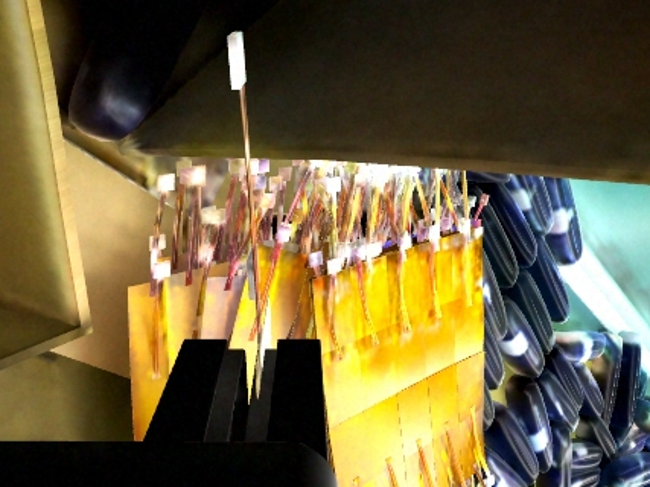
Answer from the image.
* **closest between the spot at x=516, y=350 and the flat yellow-orange strips seen at x=468, y=390:** The flat yellow-orange strips seen at x=468, y=390
* **closest between the spot at x=615, y=163 and the spot at x=169, y=32:** The spot at x=615, y=163
* **closest between the spot at x=538, y=261 and the spot at x=137, y=366:** The spot at x=137, y=366
* **closest between the spot at x=440, y=340 and the spot at x=311, y=85:** The spot at x=311, y=85
* **the spot at x=516, y=350 ↔ the spot at x=311, y=85 distance:** 37.0 cm
